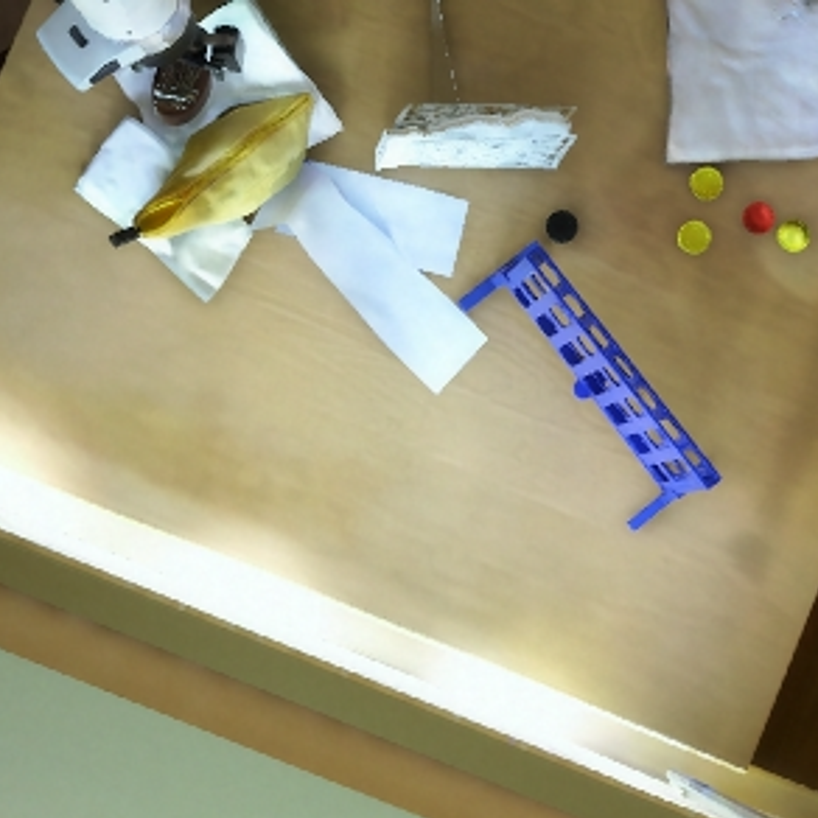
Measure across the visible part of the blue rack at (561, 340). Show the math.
Physical size ≈ 27.5 cm
Edges: (497, 269), (674, 500)
Size in the image = √((674 − 497)² + (500 − 269)²) = 291 px
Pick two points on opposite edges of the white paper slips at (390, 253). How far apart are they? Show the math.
Physical size ≈ 14.0 cm
Edges: (350, 299), (444, 193)
Size in the image = √((444 − 350)² + (299 − 193)²) = 142 px
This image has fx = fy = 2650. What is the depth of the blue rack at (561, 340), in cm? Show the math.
Distance = focal length × physical size / size in the image = 2650 × 27.5 / 291 = 250.4 cm
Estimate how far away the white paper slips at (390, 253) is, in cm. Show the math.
Distance = focal length × physical size / size in the image = 2650 × 14.0 / 142 = 261.3 cm
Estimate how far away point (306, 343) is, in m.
2.519
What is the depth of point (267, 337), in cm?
251.3
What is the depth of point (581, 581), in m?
2.559
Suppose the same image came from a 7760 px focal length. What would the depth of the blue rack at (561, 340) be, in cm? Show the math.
Distance = focal length × physical size / size in the image = 7760 × 27.5 / 291 = 733.3 cm
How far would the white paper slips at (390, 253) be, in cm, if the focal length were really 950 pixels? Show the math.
Distance = focal length × physical size / size in the image = 950 × 14.0 / 142 = 93.7 cm
